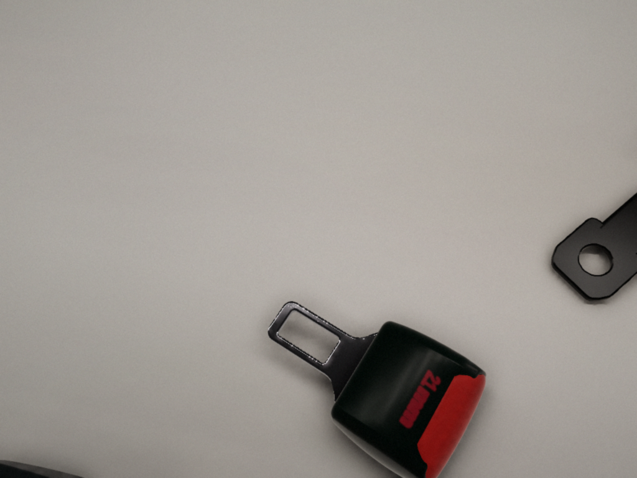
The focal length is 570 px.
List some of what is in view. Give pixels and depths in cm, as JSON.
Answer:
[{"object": "black belt extender", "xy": [402, 424], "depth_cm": 20.6}, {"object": "black seat belt buckle", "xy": [614, 231], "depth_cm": 25.2}]

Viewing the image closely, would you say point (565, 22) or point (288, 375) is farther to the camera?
point (565, 22)

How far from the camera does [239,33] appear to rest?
0.323 m

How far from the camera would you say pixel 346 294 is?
25.9 cm

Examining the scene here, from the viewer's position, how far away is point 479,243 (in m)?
0.262

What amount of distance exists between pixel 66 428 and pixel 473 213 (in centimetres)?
20.5

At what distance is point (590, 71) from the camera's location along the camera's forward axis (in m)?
0.293

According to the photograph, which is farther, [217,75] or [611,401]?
[217,75]

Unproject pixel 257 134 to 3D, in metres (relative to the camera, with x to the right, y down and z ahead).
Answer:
(-0.032, -0.054, 0.296)

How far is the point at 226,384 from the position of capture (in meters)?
0.248

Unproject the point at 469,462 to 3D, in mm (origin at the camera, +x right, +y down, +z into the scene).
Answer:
(60, 89, 228)

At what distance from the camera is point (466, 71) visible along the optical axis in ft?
0.983

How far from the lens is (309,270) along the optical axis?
0.265 meters

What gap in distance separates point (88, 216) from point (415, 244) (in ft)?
0.532

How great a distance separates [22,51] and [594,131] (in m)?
0.317

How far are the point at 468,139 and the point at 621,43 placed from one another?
0.099 meters

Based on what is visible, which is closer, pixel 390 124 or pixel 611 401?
pixel 611 401

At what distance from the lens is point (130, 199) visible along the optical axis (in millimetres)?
288
